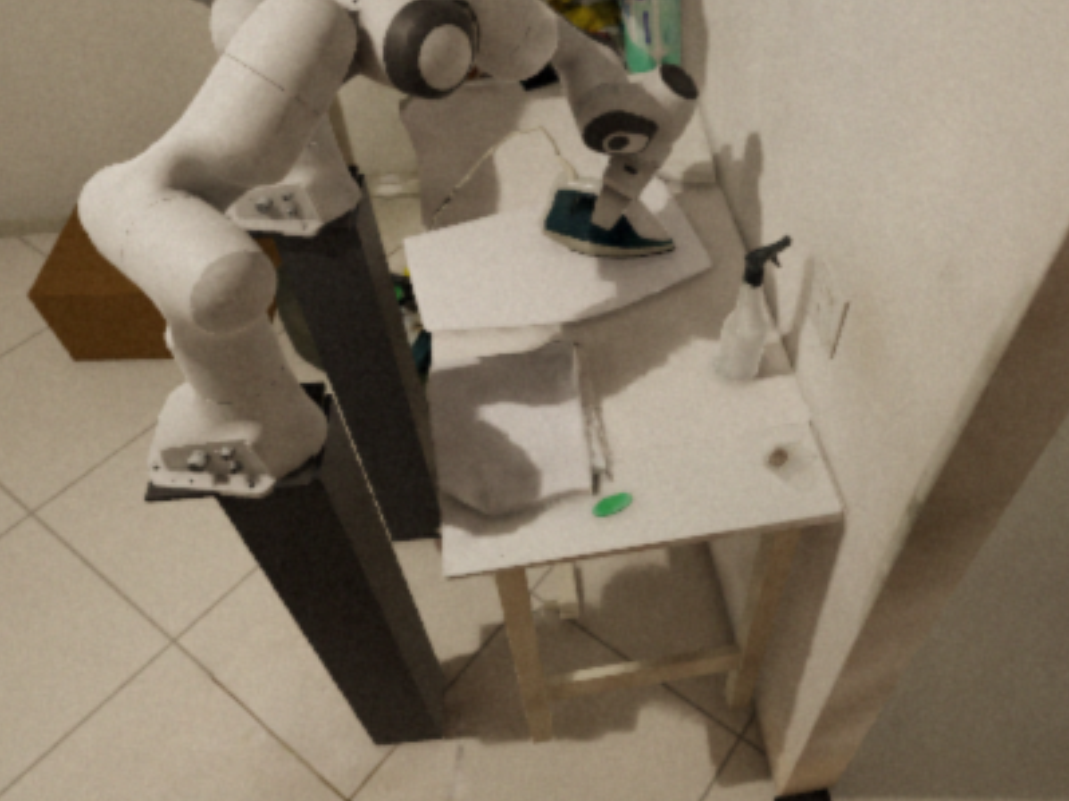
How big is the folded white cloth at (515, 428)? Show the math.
Actual size ≈ 23.3 cm
Opposite edges: (434, 442), (592, 415)
Apparent size = √((592 − 434)² + (442 − 415)²) = 160 px
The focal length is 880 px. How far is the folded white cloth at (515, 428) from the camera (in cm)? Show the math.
Depth = focal length × actual size ÷ apparent size = 880 × 23.3 ÷ 160 = 128.2 cm
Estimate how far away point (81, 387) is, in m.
2.530
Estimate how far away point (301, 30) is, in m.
0.859
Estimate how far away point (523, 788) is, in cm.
182.0
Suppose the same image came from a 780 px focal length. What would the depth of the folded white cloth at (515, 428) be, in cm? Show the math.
Depth = focal length × actual size ÷ apparent size = 780 × 23.3 ÷ 160 = 113.6 cm
